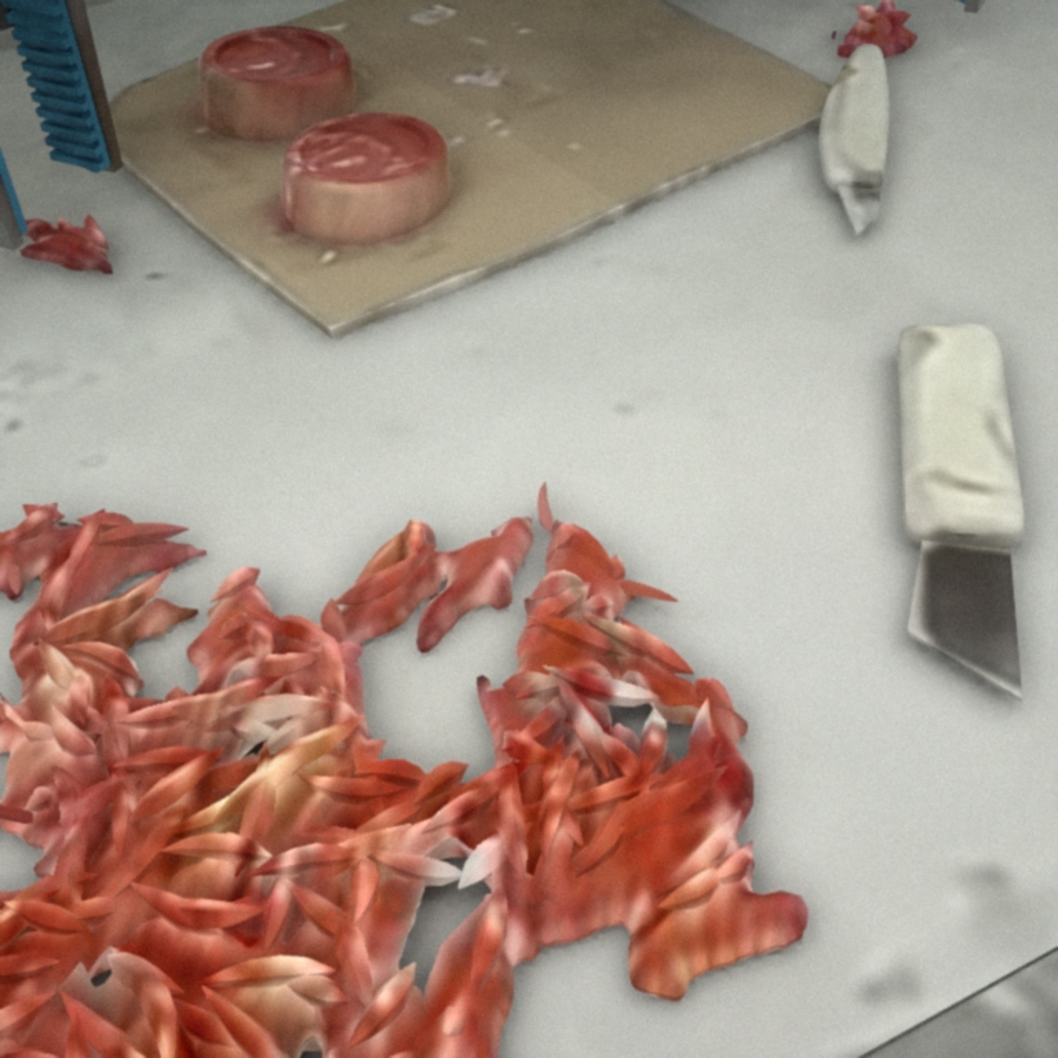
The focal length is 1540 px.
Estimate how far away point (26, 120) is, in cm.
44.0
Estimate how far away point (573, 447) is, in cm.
31.9
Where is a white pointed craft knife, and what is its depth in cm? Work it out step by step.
Location: (854, 174)
Opposite edges: (818, 136), (886, 143)
Span in the image = sqrt((886 - 818)**2 + (143 - 136)**2) = 68 px
Real span ~ 1.7 cm
Distance = focal length * real span / span in the image = 1540 * 1.7 / 68 = 38.5 cm
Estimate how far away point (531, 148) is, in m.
0.404
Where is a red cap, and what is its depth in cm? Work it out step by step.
Location: (371, 182)
Opposite edges: (281, 178), (450, 178)
Span in the image = 450 - 281 = 169 px
Real span ~ 4.1 cm
Distance = focal length * real span / span in the image = 1540 * 4.1 / 169 = 37.4 cm
